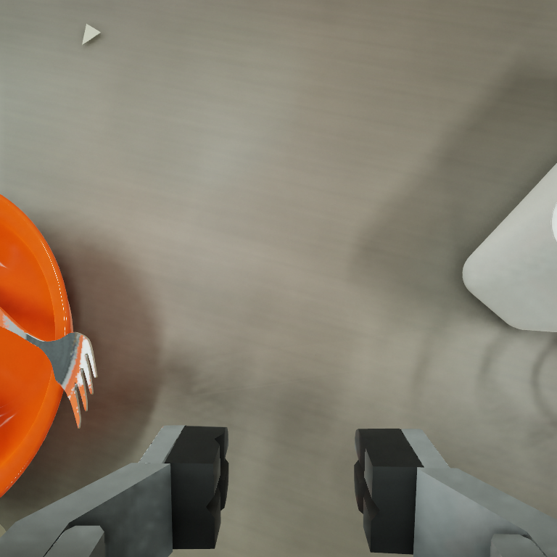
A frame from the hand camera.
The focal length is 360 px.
- From where this photo was taken, how far away is the silver utensil seen at (68, 366)?
- Somewhere near 6.1 inches.
- Straight-line distance, the silver utensil seen at (68, 366) to the surface at (116, 400)?
- Roughly 2.7 inches.
- Distance from the surface at (67, 215) to the surface at (499, 248)?
- Best guess: 9.5 inches.
- depth from camera for the surface at (116, 400)
- Maybe 8.4 inches.
- Of the surface at (541, 45) and the surface at (499, 248), which lies nearer to the camera?
- It looks like the surface at (499, 248) is nearer.
- Okay, the surface at (358, 512) versus the surface at (67, 215): which one's closer to the camera?
- The surface at (358, 512), I think.
- Is the surface at (195, 339) more distant from the camera than 5.9 inches?
- Yes.
- If you measured straight from the surface at (541, 45) to the surface at (65, 59) with a ruler, what would you get?
- Somewhere around 11.7 inches.
